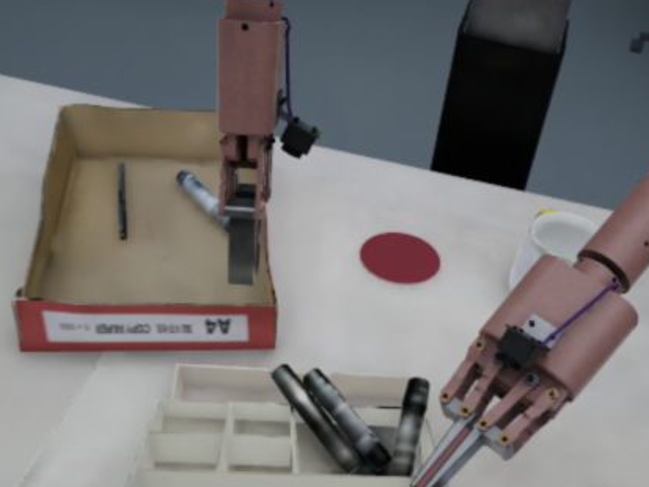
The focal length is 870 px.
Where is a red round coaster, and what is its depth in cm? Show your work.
Location: (403, 255)
Edges: (359, 259), (440, 259)
Size in the image = 440 - 359 = 81 px
Real size ≈ 9.1 cm
Distance from the camera = focal length · real size / size in the image = 870 · 9.1 / 81 = 97.7 cm
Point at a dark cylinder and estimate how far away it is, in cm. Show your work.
Location: (321, 391)
Edges: (308, 372), (384, 465)
Size in the image = √((384 - 308)² + (465 - 372)²) = 120 px
Real size ≈ 9.6 cm
Distance from the camera = focal length · real size / size in the image = 870 · 9.6 / 120 = 69.6 cm
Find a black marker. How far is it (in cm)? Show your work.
Location: (333, 440)
Edges: (277, 367), (354, 469)
Size in the image = √((354 - 277)² + (469 - 367)²) = 128 px
Real size ≈ 10.2 cm
Distance from the camera = focal length · real size / size in the image = 870 · 10.2 / 128 = 69.3 cm
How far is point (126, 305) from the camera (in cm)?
76.1
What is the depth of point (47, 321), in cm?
76.9
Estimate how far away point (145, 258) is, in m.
0.909
